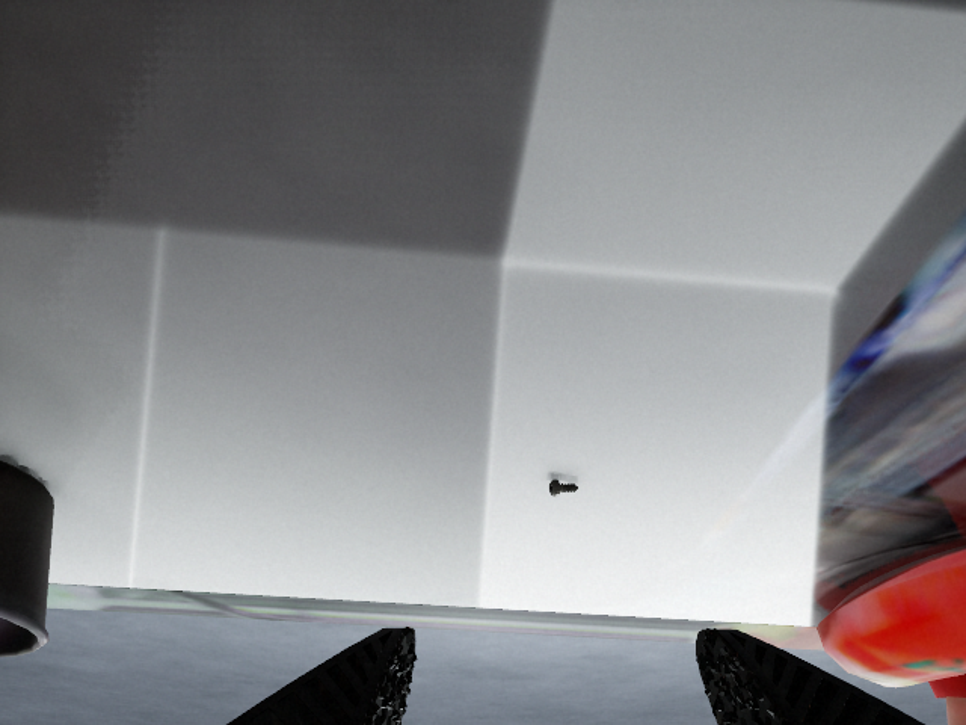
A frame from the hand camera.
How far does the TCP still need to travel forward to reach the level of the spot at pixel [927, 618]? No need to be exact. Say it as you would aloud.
Four inches
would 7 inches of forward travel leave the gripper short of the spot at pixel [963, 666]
Nope
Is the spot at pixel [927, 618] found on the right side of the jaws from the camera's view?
Yep
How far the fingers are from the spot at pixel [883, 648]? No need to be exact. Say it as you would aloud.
Ten inches
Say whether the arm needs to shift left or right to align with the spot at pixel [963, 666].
Right
